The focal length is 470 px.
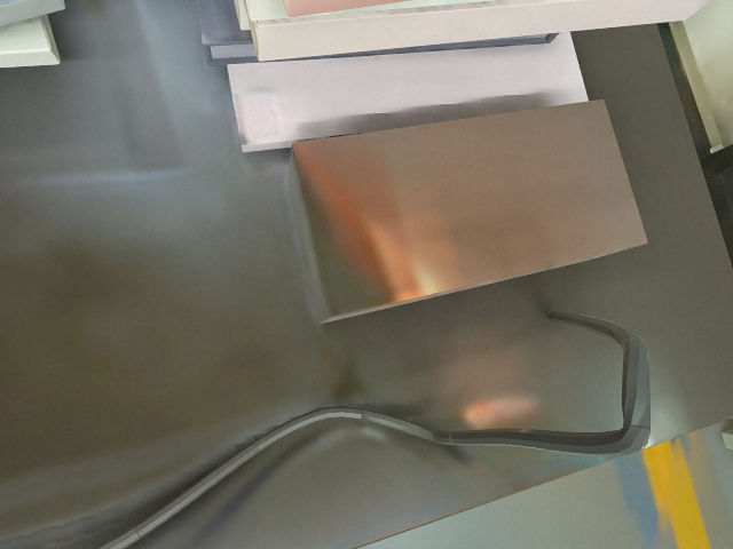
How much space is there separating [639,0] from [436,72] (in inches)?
4.00

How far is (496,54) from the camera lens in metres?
0.27

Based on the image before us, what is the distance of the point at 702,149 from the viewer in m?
1.28

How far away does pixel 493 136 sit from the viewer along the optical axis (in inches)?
8.54

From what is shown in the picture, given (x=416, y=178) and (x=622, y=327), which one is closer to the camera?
(x=622, y=327)

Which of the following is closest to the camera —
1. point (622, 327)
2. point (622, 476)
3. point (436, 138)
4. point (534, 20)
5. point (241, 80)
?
point (622, 327)

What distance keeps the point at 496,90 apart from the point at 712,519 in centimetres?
131.6

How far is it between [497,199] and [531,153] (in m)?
0.03

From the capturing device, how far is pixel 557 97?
27.6 centimetres

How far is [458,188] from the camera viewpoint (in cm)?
20.9

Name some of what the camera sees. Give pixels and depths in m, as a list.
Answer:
- power cord (637, 404): 0.106 m
- shiny copper-brown rectangle (411, 224): 0.202 m

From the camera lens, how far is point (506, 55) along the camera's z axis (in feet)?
0.90

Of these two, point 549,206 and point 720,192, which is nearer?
point 549,206

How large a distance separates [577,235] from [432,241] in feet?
0.23

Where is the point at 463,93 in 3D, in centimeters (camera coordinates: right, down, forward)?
(5.4, -10.1, 26.3)

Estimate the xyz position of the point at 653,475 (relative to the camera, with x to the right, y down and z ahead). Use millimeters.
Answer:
(669, 468, 1099)

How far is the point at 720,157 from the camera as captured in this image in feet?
3.66

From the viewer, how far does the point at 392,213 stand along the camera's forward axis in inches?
7.89
